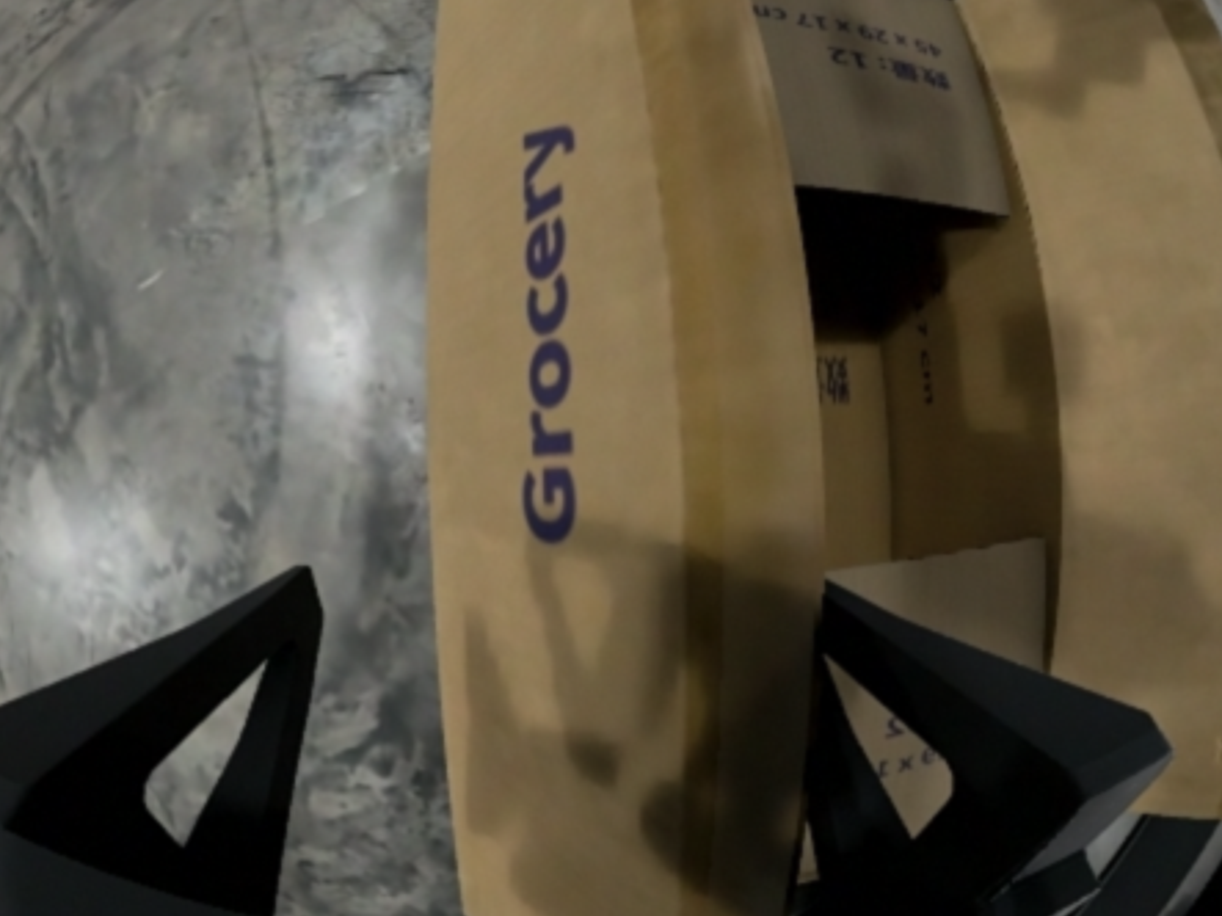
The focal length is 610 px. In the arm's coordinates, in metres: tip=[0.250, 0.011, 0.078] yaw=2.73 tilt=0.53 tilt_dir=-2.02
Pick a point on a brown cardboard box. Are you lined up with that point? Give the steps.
Brown cardboard box: pixel (850, 387)
Spot straight below the gripper: (539, 563)
Error right in the image ~ 0.220 m
Error up in the image ~ 0.075 m
Image right, in the arm's axes = (cos(yaw), sin(yaw)) = (cos(2.73), sin(2.73)) = (-0.916, 0.400)
Image up, in the arm's axes = (-sin(yaw), cos(yaw)) = (-0.400, -0.916)
Move = error right * image right + error up * image up = 0.220 * (-0.916, 0.400) + 0.075 * (-0.400, -0.916) = (-0.232, 0.019) m
Goal = tip + move = (0.250, 0.011) + (-0.232, 0.019) = (0.018, 0.030) m
Distance to move = sqrt((-0.232)**2 + 0.019**2) = 0.233 m
Lined up (within 0.02 m)? 0.233 >= 0.02, so no
